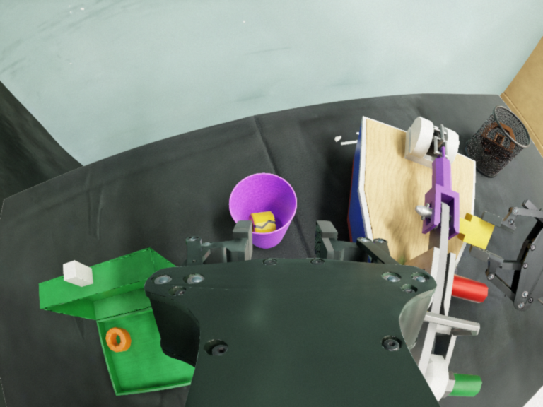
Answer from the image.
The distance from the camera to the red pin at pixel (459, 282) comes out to 16cm.
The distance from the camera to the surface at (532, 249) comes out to 14cm.
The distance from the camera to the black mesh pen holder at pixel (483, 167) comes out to 34cm.
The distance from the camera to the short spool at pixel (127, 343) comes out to 24cm.
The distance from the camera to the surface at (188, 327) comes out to 6cm.
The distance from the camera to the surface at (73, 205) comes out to 34cm.
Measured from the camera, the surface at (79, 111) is 54cm away.
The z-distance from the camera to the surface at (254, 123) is 39cm.
